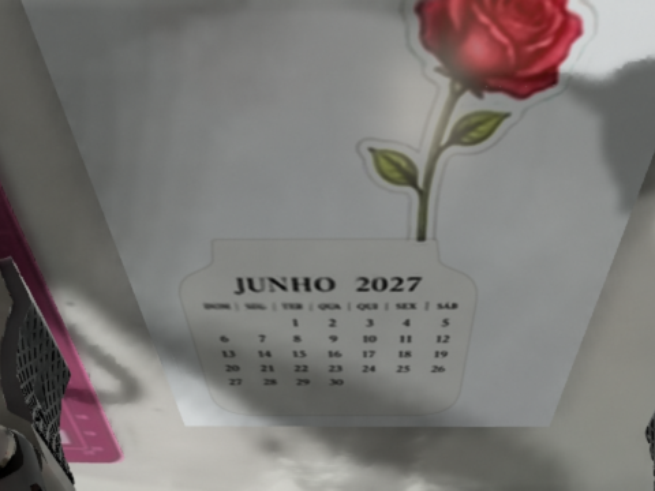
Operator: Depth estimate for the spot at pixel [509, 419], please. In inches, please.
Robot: It's about 8.0 inches away.
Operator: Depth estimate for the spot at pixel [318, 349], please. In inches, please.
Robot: It's about 7.1 inches away.
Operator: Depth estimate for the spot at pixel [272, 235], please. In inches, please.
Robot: It's about 5.9 inches away.
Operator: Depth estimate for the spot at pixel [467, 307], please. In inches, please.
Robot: It's about 6.5 inches away.
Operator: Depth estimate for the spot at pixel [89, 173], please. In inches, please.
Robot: It's about 5.5 inches away.
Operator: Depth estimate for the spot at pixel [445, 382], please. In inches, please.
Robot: It's about 7.5 inches away.
